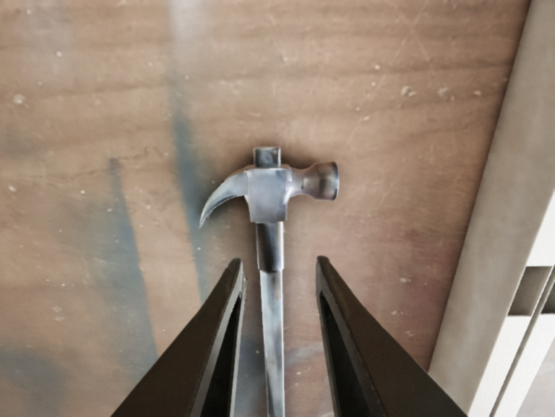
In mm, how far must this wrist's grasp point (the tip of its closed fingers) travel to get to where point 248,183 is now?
54

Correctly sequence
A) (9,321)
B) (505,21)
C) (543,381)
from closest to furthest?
(505,21) → (9,321) → (543,381)

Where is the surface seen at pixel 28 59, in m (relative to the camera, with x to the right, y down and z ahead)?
(-0.153, -0.091, 0.129)

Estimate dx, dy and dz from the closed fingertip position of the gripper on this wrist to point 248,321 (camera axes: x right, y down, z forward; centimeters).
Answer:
(-2.7, 7.4, 8.7)

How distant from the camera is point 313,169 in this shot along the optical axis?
0.131 meters

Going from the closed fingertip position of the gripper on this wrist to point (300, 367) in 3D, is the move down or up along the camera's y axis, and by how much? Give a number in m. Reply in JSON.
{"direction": "down", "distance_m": 0.129}

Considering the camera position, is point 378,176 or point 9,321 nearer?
point 378,176

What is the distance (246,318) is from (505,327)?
7.37 inches

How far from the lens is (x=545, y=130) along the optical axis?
115 millimetres

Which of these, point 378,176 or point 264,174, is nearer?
point 264,174

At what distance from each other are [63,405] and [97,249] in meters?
0.200

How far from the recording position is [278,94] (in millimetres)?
136

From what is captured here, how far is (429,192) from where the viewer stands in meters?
0.155

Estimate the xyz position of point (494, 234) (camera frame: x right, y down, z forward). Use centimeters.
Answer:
(14.8, 1.7, 14.3)

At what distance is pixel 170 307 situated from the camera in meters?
0.185

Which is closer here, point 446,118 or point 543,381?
point 446,118

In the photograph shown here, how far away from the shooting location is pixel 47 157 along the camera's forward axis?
14.7cm

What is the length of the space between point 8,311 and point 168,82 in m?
0.246

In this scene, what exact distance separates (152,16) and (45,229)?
0.562 ft

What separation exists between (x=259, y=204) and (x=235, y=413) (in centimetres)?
24.4

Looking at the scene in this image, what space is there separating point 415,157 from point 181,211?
0.175m

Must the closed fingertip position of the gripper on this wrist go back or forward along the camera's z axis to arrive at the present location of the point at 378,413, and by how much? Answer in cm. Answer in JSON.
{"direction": "back", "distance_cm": 5.8}

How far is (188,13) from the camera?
0.403ft

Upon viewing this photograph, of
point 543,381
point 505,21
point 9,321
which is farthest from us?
point 543,381

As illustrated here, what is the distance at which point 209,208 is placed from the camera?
0.439 feet

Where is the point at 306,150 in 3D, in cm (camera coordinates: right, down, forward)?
(2.0, -4.0, 14.6)

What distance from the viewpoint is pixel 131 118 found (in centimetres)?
13.9
